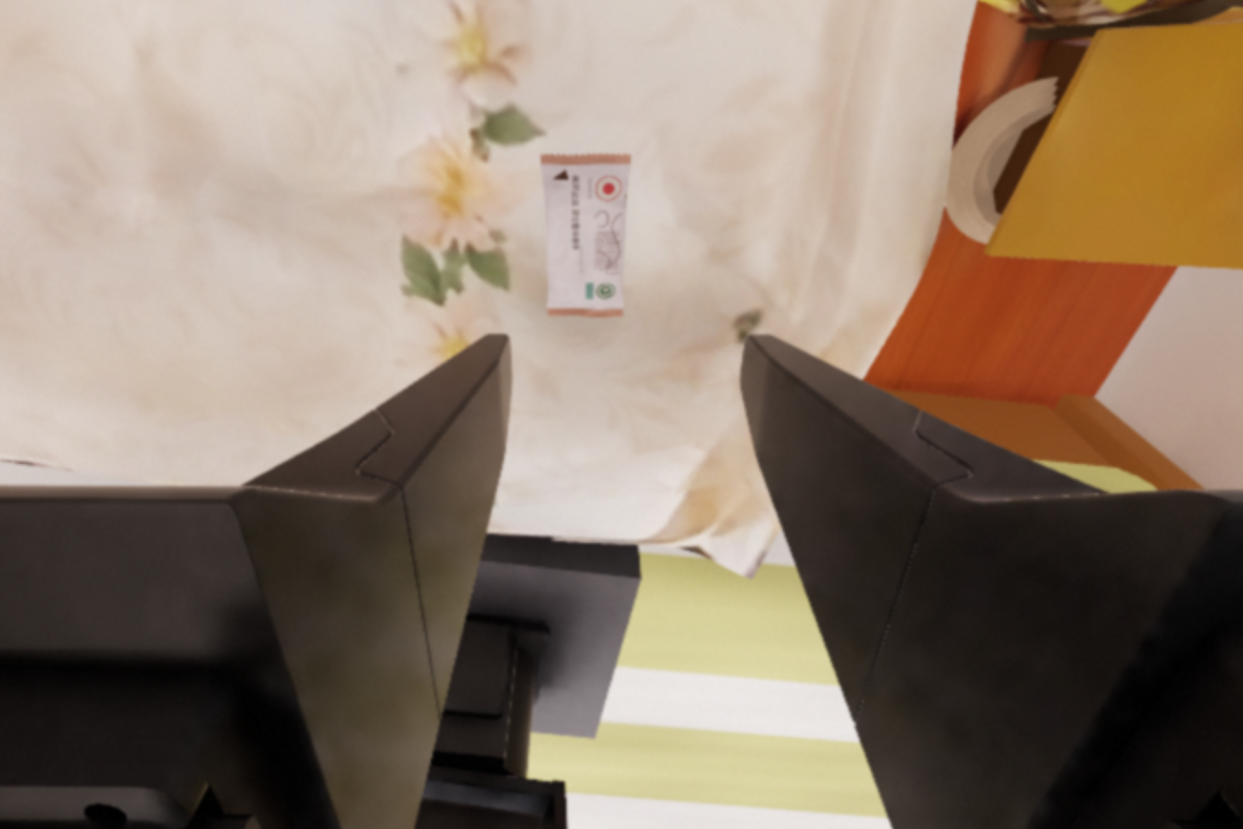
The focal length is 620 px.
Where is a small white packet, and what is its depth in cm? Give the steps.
Position in the image: (580, 246)
Edge pixels: (585, 156), (585, 317)
Apparent size = 317 - 156 = 161 px
Physical size: about 5.5 cm
Distance = focal length * physical size / apparent size = 620 * 5.5 / 161 = 21.2 cm
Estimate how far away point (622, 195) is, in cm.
19.1
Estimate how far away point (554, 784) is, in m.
0.26
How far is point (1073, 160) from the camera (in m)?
0.72
